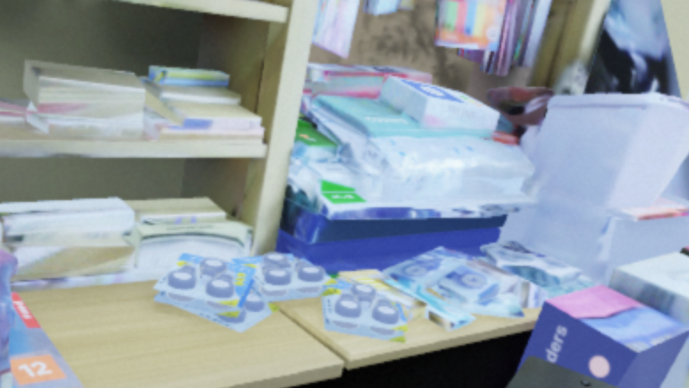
(1) What's the range from the camera to the point at (363,194)? In m, please. A rough figure will do.
Solution: 1.4
(2) What's the range from the camera to the point at (367,312)? In m, please. A rough figure will do.
Solution: 1.2
(3) What's the range from the camera to the point at (431,116)? In m, please. A rough figure will do.
Solution: 1.5
(4) What's the range from the camera to the point at (413,381)? In m, please. A rough figure will do.
Solution: 1.2
(5) What's the range from the camera to the point at (77,225)? In m, please. A rough figure will do.
Solution: 1.1
